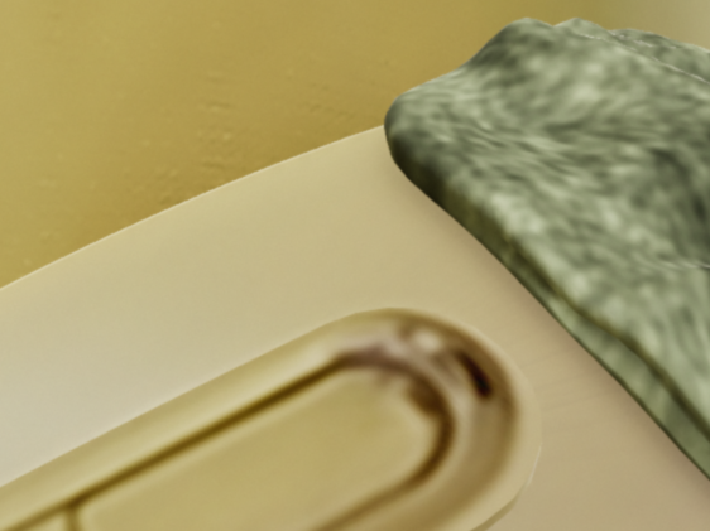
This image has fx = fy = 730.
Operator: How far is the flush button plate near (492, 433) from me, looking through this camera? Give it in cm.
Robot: It's 9.9 centimeters away.
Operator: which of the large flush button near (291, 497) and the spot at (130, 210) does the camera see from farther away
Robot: The spot at (130, 210), it's more distant.
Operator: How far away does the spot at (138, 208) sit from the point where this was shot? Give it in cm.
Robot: That's 29.0 centimeters.
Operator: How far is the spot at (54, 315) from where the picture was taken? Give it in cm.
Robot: The spot at (54, 315) sits about 13.4 centimeters away.
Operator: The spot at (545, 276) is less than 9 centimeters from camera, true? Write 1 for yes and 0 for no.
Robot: 0
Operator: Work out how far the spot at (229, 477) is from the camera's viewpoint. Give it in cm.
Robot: 9.9 centimeters or so.
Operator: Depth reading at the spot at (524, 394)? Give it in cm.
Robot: It's about 10.4 centimeters away.
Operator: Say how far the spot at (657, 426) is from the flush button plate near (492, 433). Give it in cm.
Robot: roughly 2.6 centimeters
